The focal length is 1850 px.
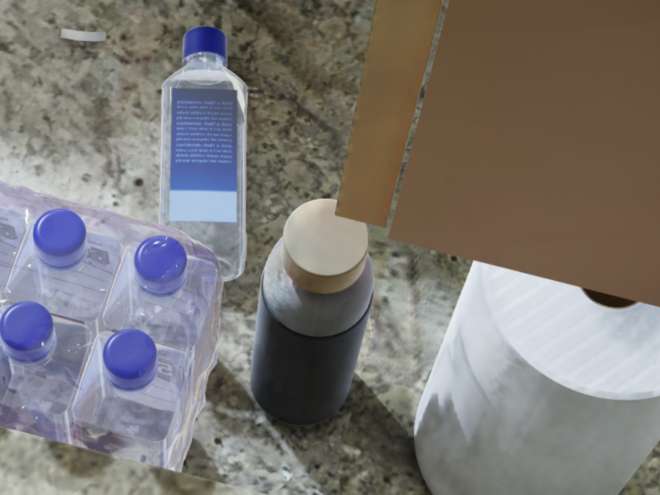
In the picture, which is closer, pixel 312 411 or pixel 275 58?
pixel 312 411

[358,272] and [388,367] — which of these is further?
[388,367]

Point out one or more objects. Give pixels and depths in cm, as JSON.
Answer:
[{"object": "clear water bottle", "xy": [196, 202], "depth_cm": 123.3}, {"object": "small white scrap", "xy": [84, 35], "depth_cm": 134.5}, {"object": "cabinet door", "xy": [415, 29], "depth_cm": 53.3}]

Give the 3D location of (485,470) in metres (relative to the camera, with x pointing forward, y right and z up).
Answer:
(1.113, 0.094, -0.134)

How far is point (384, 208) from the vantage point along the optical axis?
2.096 ft

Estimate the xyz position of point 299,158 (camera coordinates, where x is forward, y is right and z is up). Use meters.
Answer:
(1.320, -0.021, 0.064)

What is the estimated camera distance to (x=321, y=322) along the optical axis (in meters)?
1.073

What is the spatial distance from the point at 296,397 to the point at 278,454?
0.203ft

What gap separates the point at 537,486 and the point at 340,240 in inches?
7.70

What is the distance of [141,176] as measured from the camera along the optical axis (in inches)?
51.31

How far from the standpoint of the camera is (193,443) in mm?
1225

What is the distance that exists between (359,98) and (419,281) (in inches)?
28.20

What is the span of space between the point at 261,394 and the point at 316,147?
20.5cm

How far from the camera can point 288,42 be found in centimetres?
135.8

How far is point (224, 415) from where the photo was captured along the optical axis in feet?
4.050

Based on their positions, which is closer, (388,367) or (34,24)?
(388,367)

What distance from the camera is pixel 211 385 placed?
1243mm

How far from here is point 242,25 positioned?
1362mm
